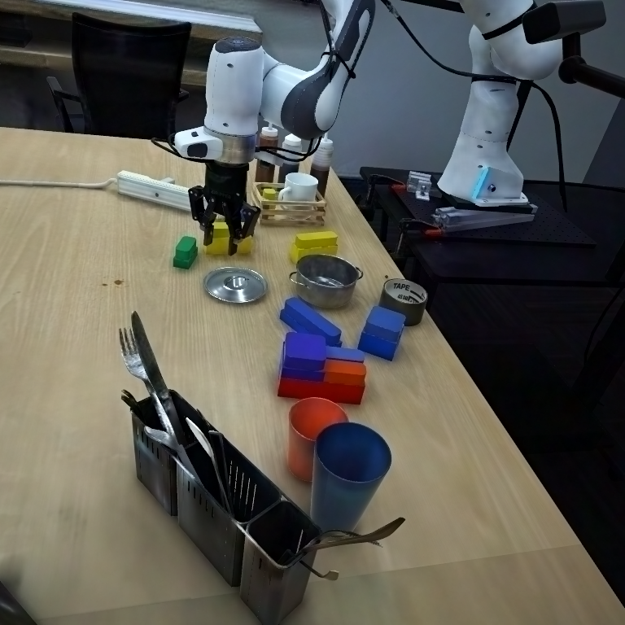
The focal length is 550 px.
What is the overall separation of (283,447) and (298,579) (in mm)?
231

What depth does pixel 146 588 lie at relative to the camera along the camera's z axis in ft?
1.825

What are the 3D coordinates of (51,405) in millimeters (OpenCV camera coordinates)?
(-350, 125, 732)

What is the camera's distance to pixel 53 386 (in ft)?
2.492

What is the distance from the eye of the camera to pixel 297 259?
1.136 m

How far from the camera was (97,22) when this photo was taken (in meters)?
1.939

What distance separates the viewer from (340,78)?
876 millimetres

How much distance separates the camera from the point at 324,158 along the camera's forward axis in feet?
4.509

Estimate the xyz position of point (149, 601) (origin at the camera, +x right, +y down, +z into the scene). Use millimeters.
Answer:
(-163, 290, 546)

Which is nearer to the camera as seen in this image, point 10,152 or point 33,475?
point 33,475

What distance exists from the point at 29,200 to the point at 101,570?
2.952 feet

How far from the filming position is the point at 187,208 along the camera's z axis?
1258 mm

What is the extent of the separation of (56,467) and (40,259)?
497 millimetres

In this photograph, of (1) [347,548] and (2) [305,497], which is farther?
(2) [305,497]

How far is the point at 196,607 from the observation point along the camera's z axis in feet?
1.802

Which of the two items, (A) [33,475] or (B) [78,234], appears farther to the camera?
(B) [78,234]

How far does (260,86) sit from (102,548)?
26.72 inches
